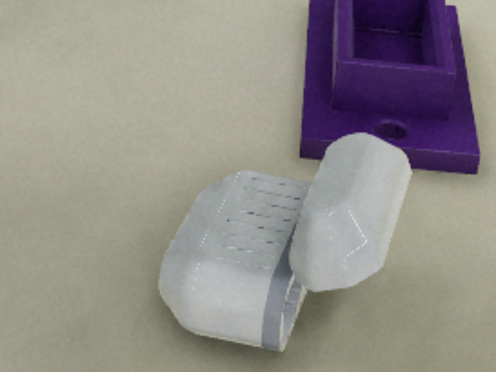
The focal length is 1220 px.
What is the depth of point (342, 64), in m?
0.352
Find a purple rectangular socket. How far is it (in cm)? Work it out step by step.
Position in the image: (404, 48)
Endpoints: (305, 65), (466, 75)
Size in the image = √((466 - 305)² + (75 - 65)²) = 161 px
Physical size ≈ 5.2 cm
Distance = focal length × physical size / size in the image = 1220 × 5.2 / 161 = 39.4 cm
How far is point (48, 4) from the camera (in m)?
0.406
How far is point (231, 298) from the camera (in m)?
0.270
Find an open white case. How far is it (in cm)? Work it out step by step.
Position in the image: (278, 227)
Endpoints: (180, 323), (391, 145)
Size in the image = √((391 - 180)² + (323 - 145)²) = 276 px
Physical size ≈ 6.4 cm
Distance = focal length × physical size / size in the image = 1220 × 6.4 / 276 = 28.3 cm
